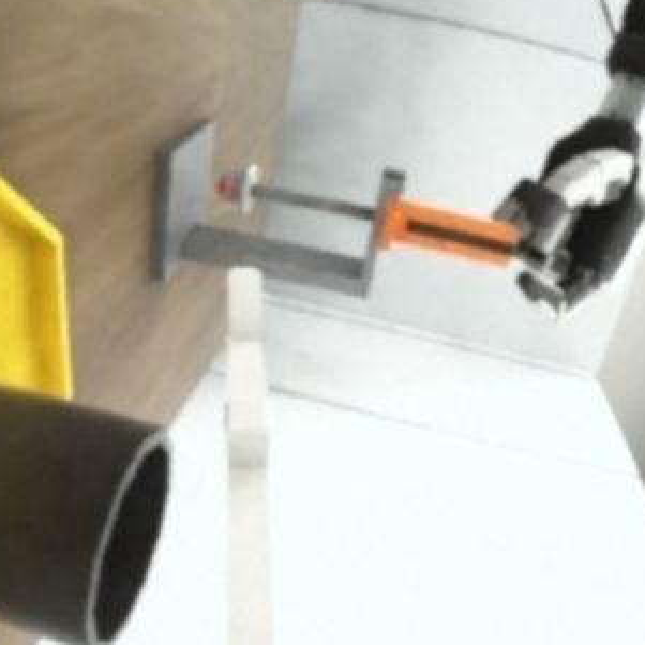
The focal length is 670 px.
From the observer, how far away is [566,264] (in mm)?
438

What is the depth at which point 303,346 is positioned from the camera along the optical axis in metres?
0.731

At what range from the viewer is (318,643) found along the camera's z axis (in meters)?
0.373

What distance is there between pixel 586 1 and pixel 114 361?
0.614 m

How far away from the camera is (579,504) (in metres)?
0.553

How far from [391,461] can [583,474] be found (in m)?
0.197

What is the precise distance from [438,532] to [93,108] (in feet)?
1.269

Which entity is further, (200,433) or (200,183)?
(200,433)

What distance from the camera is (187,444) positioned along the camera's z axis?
0.530 metres

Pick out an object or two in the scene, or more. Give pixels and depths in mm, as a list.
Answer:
- grey metal stand (178,163): 360 mm

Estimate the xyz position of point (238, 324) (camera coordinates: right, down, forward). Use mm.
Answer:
(-11, 0, 85)

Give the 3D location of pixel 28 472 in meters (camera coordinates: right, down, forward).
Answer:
(-0.067, 0.035, 0.142)

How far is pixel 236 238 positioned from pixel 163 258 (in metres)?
0.055

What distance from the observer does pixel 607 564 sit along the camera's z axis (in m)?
0.483

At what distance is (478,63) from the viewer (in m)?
0.681

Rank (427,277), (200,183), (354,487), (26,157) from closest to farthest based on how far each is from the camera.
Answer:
(26,157) → (200,183) → (354,487) → (427,277)

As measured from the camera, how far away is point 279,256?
0.404m

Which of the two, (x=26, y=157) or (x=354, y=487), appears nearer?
(x=26, y=157)
